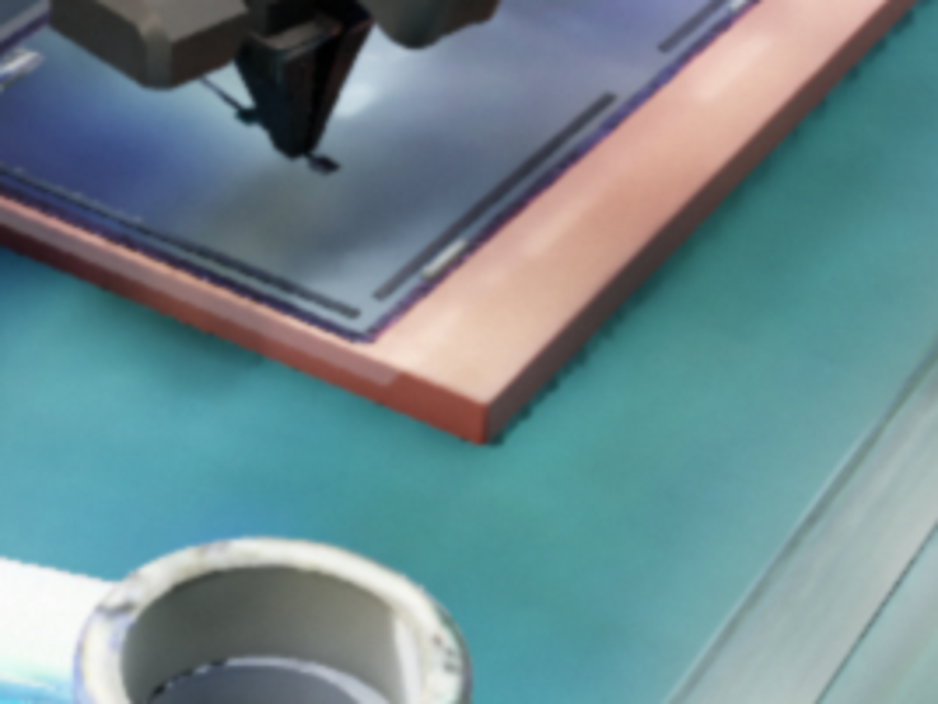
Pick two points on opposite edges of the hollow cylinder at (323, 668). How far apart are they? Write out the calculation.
Actual size ≈ 11.1 cm
Opposite edges: (74, 668), (472, 668)
Size in pixels = 472 − 74 = 398 px
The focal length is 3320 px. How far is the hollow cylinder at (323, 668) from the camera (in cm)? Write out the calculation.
Distance from the camera = focal length × actual size ÷ size in pixels = 3320 × 11.1 ÷ 398 = 92.6 cm
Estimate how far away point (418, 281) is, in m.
1.204
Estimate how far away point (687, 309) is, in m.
1.232
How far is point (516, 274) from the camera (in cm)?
121.3
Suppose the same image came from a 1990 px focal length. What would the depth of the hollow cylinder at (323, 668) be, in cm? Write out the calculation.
Distance from the camera = focal length × actual size ÷ size in pixels = 1990 × 11.1 ÷ 398 = 55.5 cm
